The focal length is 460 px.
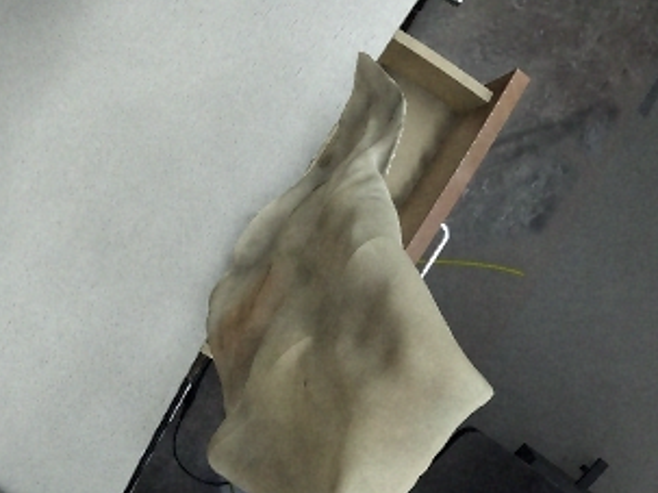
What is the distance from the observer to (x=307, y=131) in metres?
0.383

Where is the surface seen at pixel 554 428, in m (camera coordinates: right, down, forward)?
(0.786, 0.623, 1.384)

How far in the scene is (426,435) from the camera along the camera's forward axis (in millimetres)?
102

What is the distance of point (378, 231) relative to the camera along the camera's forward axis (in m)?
0.141

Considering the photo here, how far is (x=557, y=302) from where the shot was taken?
131.4 centimetres

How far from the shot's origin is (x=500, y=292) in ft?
4.278

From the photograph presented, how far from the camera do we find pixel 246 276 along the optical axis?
348mm

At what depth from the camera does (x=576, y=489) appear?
1306mm

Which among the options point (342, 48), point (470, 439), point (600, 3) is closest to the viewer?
point (342, 48)

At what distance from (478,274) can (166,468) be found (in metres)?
1.194

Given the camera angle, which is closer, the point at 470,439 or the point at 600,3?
the point at 470,439

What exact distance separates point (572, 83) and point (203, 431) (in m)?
1.577

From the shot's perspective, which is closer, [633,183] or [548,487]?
[548,487]

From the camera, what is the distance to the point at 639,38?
1188 millimetres

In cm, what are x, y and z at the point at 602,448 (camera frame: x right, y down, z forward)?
(103.0, 74.3, 140.7)

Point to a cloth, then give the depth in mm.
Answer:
(305, 287), 216 mm

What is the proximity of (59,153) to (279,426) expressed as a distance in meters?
0.359

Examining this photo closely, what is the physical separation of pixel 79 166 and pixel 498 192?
1.135m
